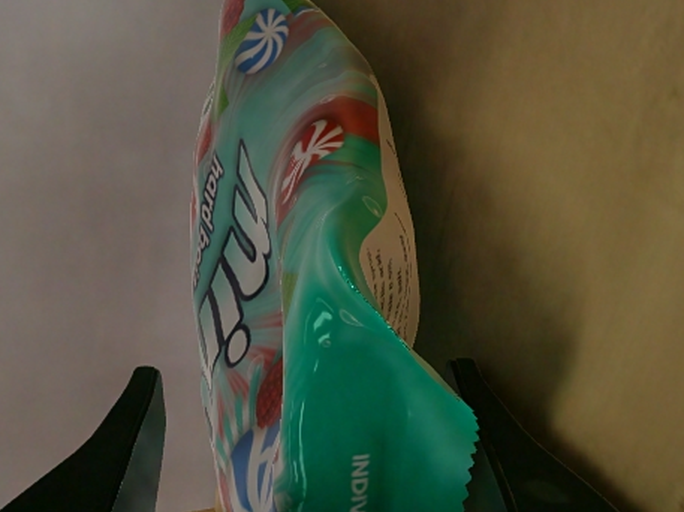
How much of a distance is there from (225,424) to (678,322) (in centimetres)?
9.9

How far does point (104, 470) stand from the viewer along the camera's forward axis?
14.6 cm

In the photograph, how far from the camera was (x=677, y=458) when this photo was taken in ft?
0.44

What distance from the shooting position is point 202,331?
0.729ft

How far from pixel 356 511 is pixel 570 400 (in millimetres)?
37

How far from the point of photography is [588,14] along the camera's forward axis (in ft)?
0.47

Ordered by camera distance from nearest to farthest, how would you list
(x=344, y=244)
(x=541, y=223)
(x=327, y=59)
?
(x=344, y=244) → (x=541, y=223) → (x=327, y=59)

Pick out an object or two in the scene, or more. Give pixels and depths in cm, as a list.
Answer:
- teal candy bag (334,416): 15.2 cm

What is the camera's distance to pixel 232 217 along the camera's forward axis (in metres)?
0.22

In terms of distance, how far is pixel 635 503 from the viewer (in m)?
0.14

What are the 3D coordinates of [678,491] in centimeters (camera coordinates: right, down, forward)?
(4.4, 3.1, 13.4)

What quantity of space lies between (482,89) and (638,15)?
0.04 m

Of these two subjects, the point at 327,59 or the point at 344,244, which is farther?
the point at 327,59

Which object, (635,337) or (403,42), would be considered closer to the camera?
(635,337)

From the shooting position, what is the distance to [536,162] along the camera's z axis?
6.25 inches

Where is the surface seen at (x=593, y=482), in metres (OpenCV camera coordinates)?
(0.037, 0.034, 0.152)

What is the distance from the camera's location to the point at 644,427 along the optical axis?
0.457ft

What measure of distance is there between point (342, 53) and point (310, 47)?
0.01 m
